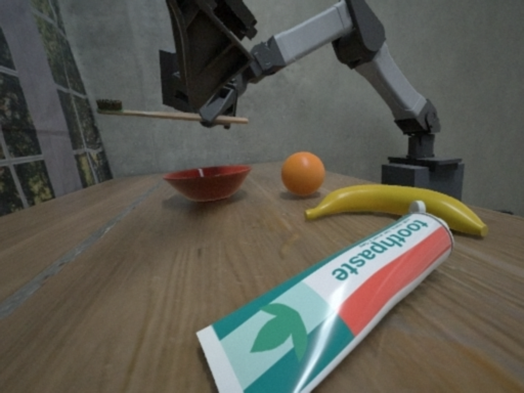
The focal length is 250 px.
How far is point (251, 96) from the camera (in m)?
1.074
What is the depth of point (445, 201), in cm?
24.1
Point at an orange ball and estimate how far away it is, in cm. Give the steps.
Location: (298, 178)
Opposite edges: (281, 173), (325, 173)
Apparent span = 325 - 281 = 44 px
True span: about 7.2 cm
Distance = focal length * true span / apparent span = 250 * 7.2 / 44 = 40.9 cm
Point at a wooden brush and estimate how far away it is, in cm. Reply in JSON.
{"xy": [114, 108], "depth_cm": 30.2}
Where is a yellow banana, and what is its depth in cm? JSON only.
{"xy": [392, 199], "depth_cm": 28.3}
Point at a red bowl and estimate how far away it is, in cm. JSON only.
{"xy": [198, 182], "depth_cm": 39.7}
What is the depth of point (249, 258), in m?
0.222
